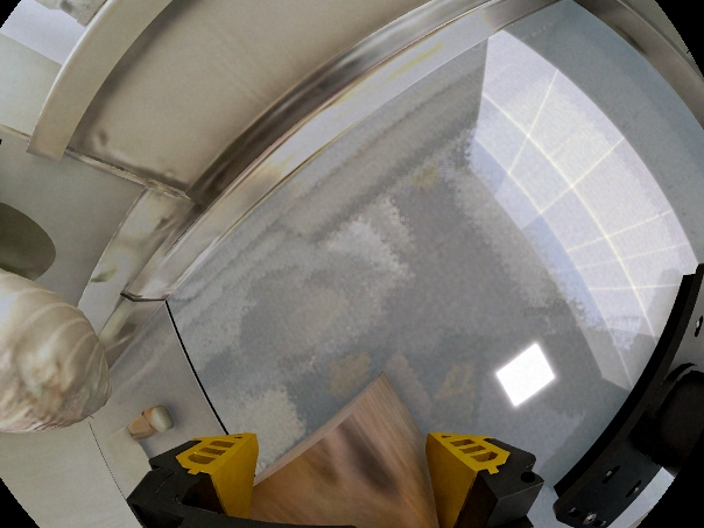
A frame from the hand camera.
Measured from the fingertips, the point at (75, 261) is 21.5 cm away.
Your fingertips get to the point at (254, 78) if you move the hand 4.9 cm left, 20.4 cm up and 0.5 cm forward.
The end effector points straight at the point at (296, 75) after shifting 2.7 cm left and 21.3 cm up.
